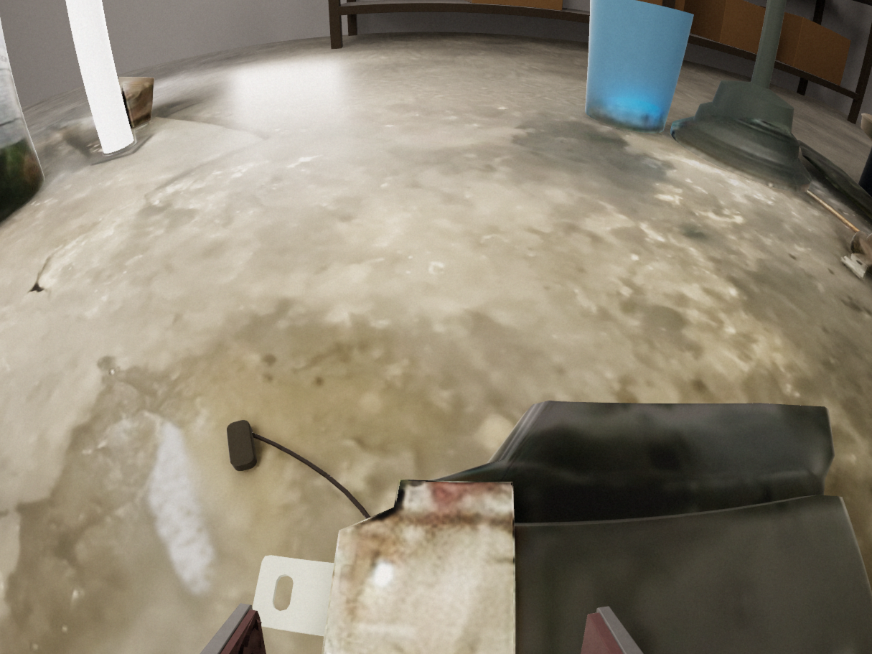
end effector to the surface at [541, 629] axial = 2 cm
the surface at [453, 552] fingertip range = 4 cm
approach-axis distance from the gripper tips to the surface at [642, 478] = 7 cm
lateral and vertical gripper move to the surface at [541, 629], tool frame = right 4 cm, down 1 cm
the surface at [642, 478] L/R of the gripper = right
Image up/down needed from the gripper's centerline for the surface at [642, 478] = up
